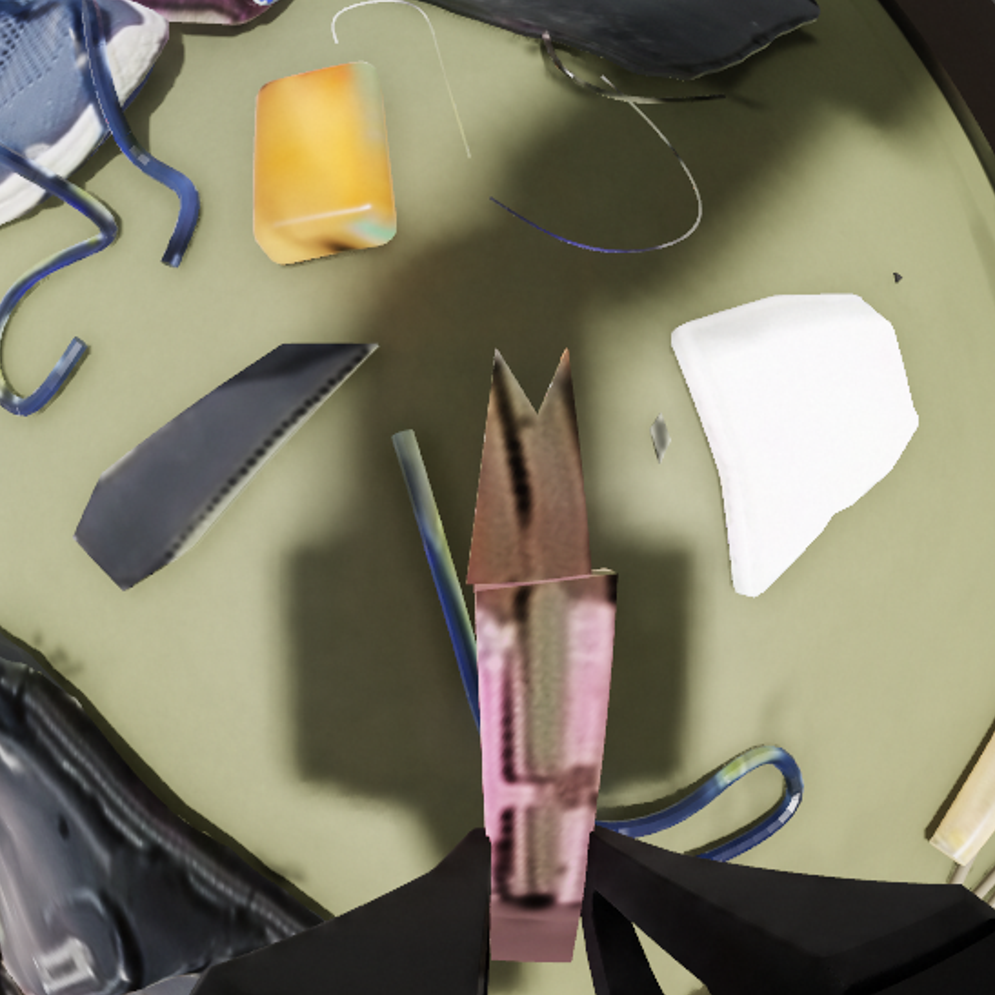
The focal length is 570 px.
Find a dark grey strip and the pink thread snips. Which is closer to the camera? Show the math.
Dark grey strip: pixel (124, 517), depth ≈ 15.1 cm
Pink thread snips: pixel (533, 664), depth ≈ 8.5 cm
Depths: 8.5 < 15.1
Closer: pink thread snips
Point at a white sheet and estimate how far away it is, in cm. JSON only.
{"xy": [837, 366], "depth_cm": 14.3}
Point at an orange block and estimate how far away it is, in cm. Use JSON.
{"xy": [335, 173], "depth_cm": 13.2}
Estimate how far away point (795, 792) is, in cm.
14.7
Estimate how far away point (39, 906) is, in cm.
10.9
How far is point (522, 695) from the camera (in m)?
0.085
